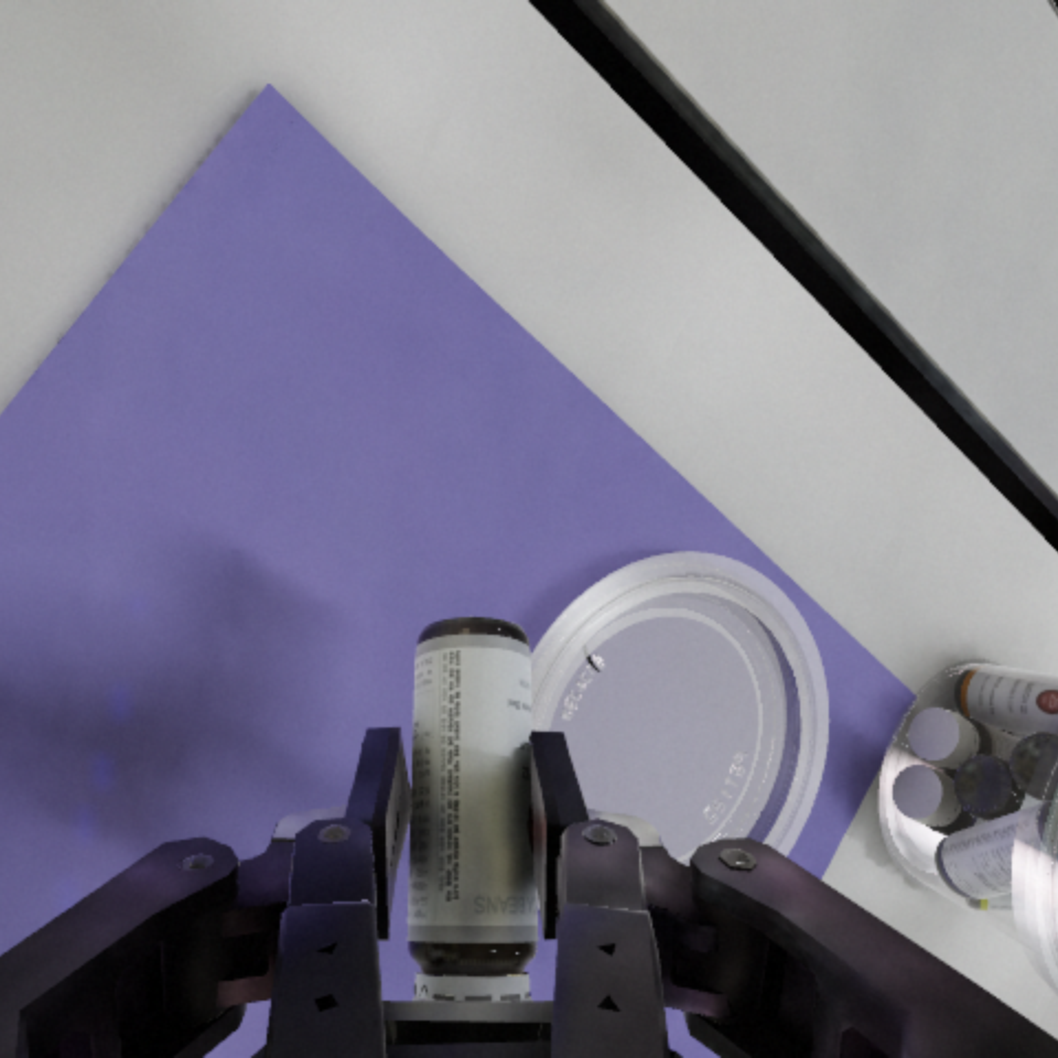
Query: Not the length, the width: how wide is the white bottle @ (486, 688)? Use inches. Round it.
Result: Close to 1 inch.
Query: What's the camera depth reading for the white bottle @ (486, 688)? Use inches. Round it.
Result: Roughly 7 inches.
